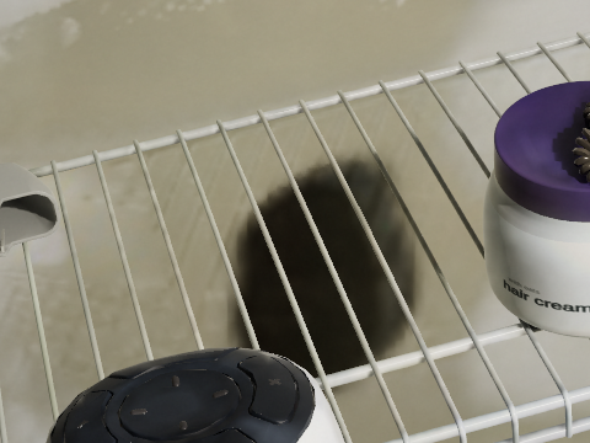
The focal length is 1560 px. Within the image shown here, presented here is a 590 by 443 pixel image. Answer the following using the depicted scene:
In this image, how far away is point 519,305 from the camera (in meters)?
0.734

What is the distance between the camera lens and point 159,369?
0.407 m

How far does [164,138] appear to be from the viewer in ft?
3.038

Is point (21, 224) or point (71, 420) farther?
point (21, 224)

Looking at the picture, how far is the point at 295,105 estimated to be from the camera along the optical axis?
3.071 feet

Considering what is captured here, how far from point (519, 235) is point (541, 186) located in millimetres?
31

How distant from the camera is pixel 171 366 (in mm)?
408

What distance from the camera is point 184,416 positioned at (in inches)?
15.22

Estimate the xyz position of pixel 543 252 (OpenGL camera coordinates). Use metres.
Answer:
(0.112, -0.014, -0.705)

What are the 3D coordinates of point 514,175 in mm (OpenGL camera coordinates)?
(99, 21, -702)

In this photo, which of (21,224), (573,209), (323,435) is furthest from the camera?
(21,224)

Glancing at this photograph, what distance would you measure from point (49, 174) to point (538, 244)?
1.100ft

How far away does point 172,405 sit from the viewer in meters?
0.392

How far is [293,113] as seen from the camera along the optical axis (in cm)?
93.6

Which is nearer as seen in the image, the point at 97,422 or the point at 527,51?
the point at 97,422

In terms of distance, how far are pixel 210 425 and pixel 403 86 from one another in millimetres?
586

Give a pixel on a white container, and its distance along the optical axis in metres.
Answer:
[537, 288], 0.718 metres
